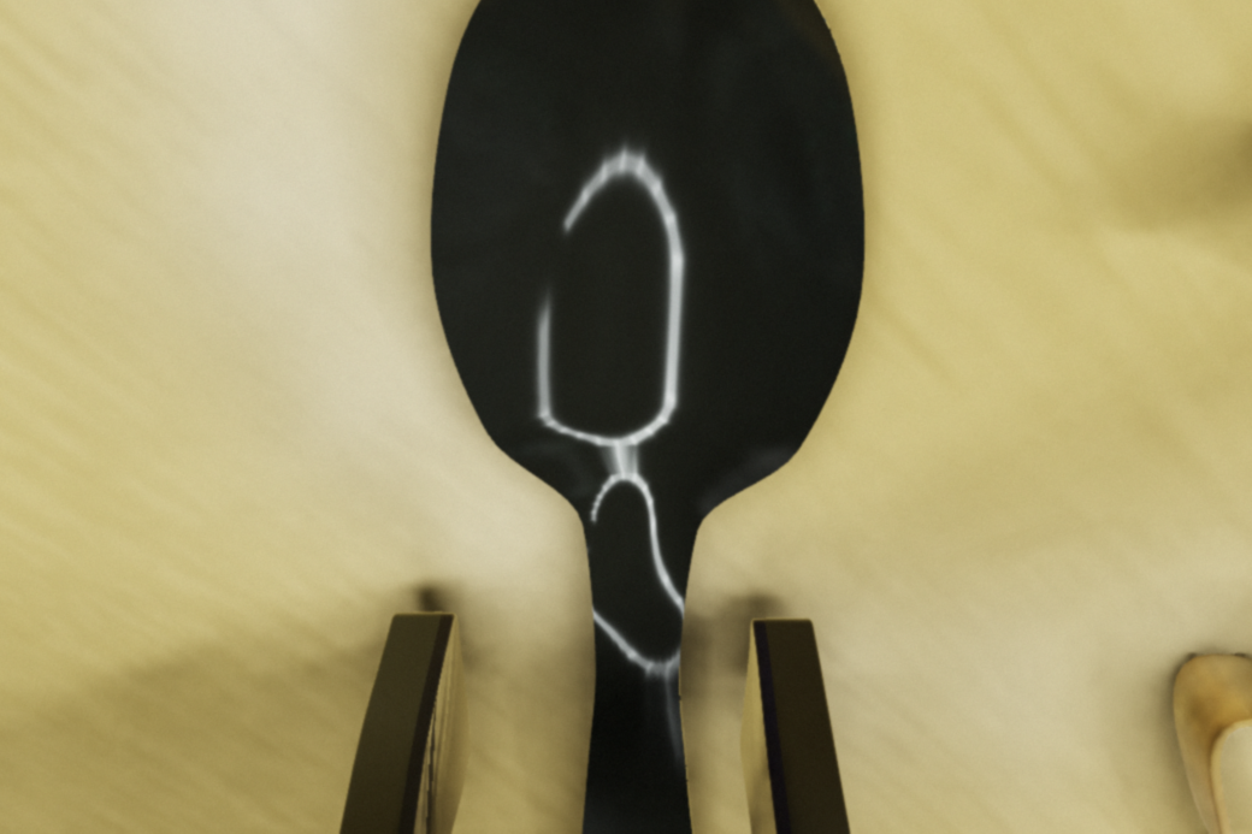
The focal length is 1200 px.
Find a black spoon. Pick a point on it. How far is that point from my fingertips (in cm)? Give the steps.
Where the fingertips would meet: pixel (603, 677), depth ≈ 13.7 cm
Black spoon: pixel (613, 161), depth ≈ 10.6 cm
Ahead = object depth − fingertip depth = 10.6 − 13.7 = -3.1 cm
Right of the fingertips ≈ 0.2 cm
Down from the fingertips ≈ -5.3 cm
Distance = √(ahead² + right² + down²) = √((-3.1)² + 0.2² + (-5.3)²) = 6.1 cm
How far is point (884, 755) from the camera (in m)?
0.151
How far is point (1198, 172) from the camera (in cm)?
10.8
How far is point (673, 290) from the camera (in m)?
0.113
